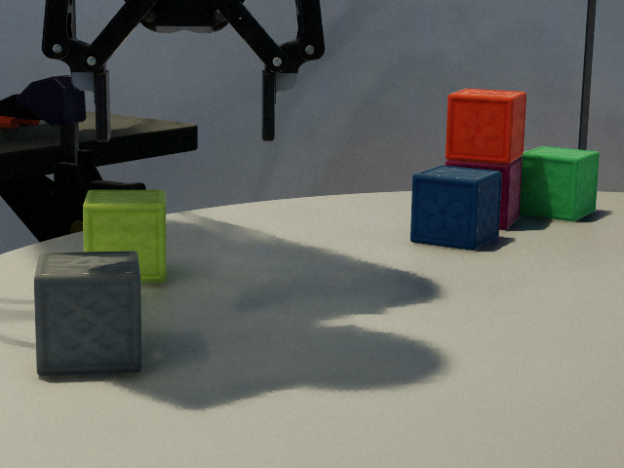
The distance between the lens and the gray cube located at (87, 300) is 64.2 cm.
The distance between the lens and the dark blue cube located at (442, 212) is 94.9 cm.
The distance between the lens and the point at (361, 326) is 74.8 cm.
